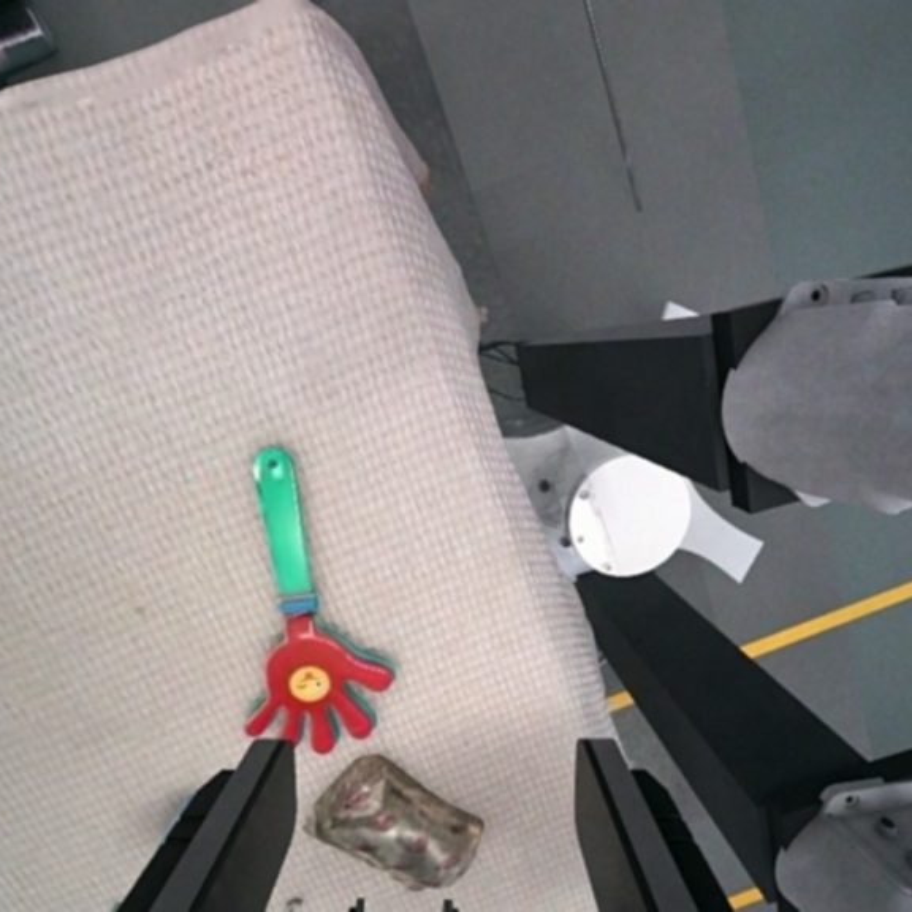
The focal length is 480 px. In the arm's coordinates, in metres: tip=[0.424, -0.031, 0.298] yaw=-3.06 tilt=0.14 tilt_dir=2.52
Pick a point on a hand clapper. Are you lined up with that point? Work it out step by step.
Hand clapper: at (304, 659)
Going straight down, the gripper lands at: (410, 459)
Offset right in the image ≈ -0.092 m
Offset up in the image ≈ -0.163 m
Image right, in the arm's axes = (cos(yaw), sin(yaw)) = (cos(-3.06), sin(-3.06)) = (-0.997, -0.082)
Image up, in the arm's axes = (-sin(yaw), cos(yaw)) = (0.082, -0.997)
Move = offset right × image right + offset up × image up = -0.092 × (-0.997, -0.082) + (-0.163) × (0.082, -0.997) = (0.078, 0.170) m
Target = tip + move = (0.424, -0.031) + (0.078, 0.170) = (0.502, 0.139) m
Length of the move = √(0.078² + 0.170²) = 0.187 m
Lined up (within 0.02 m)? 0.187 ≥ 0.02, so no
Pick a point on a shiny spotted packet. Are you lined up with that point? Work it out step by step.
Shiny spotted packet: at (387, 816)
Going straight down, the gripper lands at: (410, 459)
Offset right in the image ≈ -0.029 m
Offset up in the image ≈ -0.312 m
Image right, in the arm's axes = (cos(yaw), sin(yaw)) = (cos(-3.06), sin(-3.06)) = (-0.997, -0.082)
Image up, in the arm's axes = (-sin(yaw), cos(yaw)) = (0.082, -0.997)
Move = offset right × image right + offset up × image up = -0.029 × (-0.997, -0.082) + (-0.312) × (0.082, -0.997) = (0.003, 0.313) m
Target = tip + move = (0.424, -0.031) + (0.003, 0.313) = (0.427, 0.282) m
Length of the move = √(0.003² + 0.313²) = 0.313 m
Lined up (within 0.02 m)? 0.313 ≥ 0.02, so no
